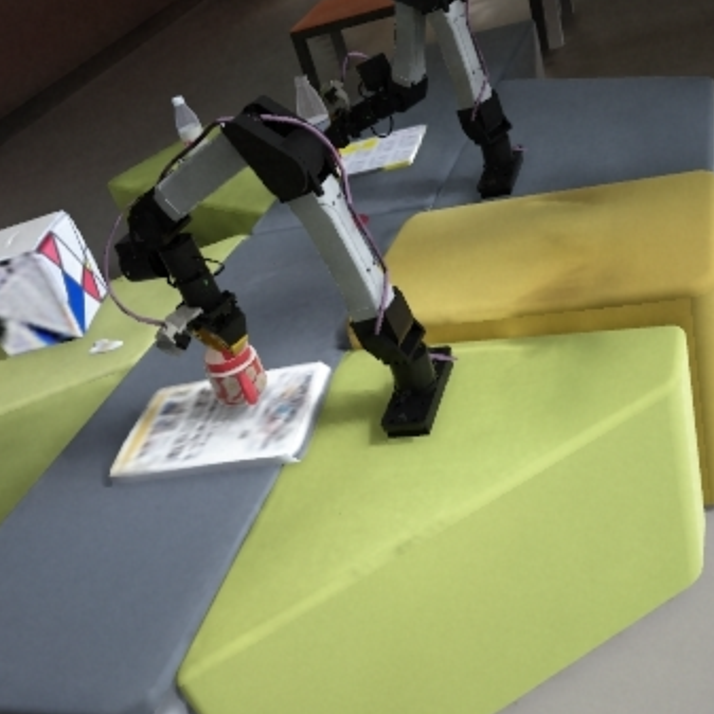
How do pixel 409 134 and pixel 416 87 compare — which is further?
pixel 409 134

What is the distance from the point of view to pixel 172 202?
131.2 centimetres

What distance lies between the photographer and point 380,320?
4.217ft

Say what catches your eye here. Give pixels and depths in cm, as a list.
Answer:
- white patterned box (62, 287): 194.1 cm
- white book (172, 424): 152.9 cm

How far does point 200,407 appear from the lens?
1.550m

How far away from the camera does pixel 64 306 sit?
1.946 meters

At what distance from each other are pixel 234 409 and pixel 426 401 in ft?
1.166

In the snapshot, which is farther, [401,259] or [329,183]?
[401,259]

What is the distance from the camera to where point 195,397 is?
158.4 cm

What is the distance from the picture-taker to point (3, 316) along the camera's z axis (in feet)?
6.448

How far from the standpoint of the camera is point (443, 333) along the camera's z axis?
5.000ft

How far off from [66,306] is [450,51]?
3.086 feet

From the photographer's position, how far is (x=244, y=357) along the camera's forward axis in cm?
146.8

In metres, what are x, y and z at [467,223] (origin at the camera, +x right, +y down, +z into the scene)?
(0.211, -0.253, 1.774)

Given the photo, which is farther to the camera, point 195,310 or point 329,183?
point 195,310

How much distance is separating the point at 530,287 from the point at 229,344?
492mm

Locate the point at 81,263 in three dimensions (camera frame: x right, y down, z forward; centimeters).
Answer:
(-60.8, -20.3, 206.0)

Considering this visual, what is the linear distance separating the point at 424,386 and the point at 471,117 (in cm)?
79.8
